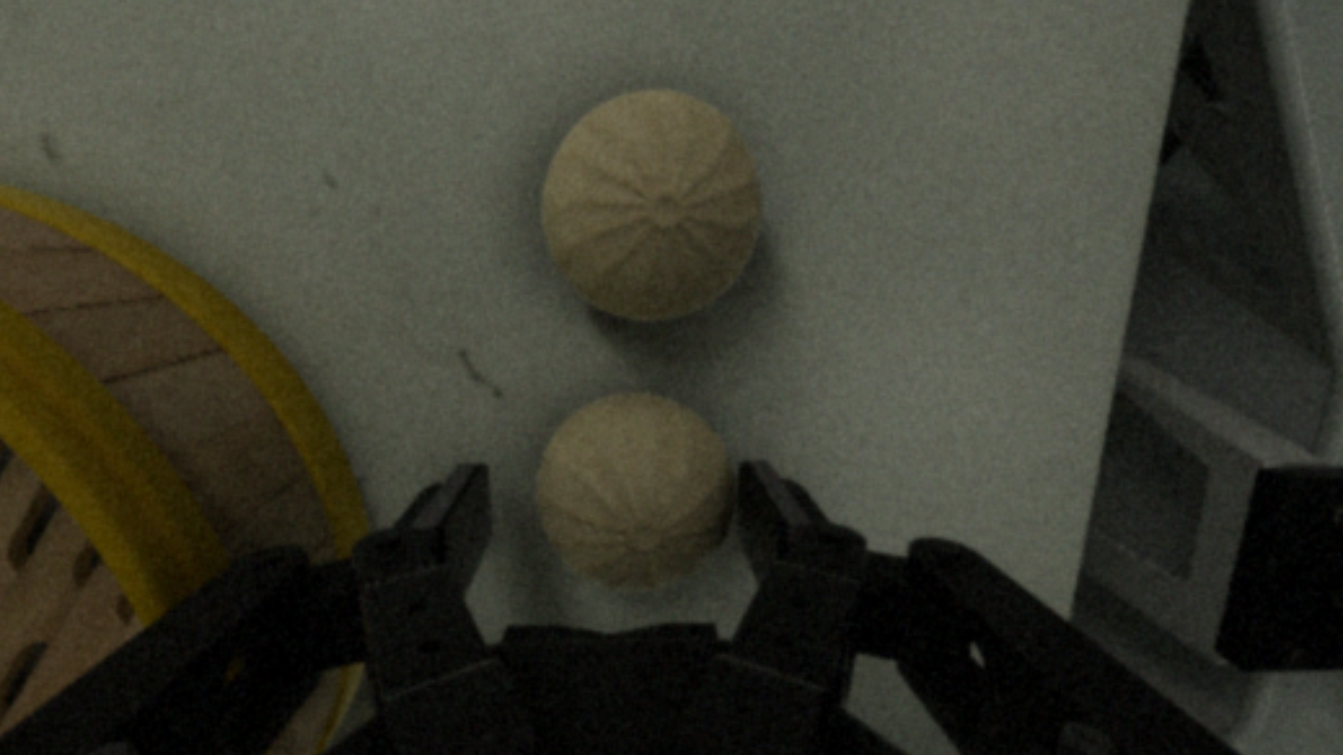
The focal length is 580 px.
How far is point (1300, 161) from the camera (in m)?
0.17
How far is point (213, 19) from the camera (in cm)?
14.0
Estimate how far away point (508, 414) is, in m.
0.16
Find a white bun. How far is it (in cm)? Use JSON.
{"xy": [671, 474], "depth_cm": 13.0}
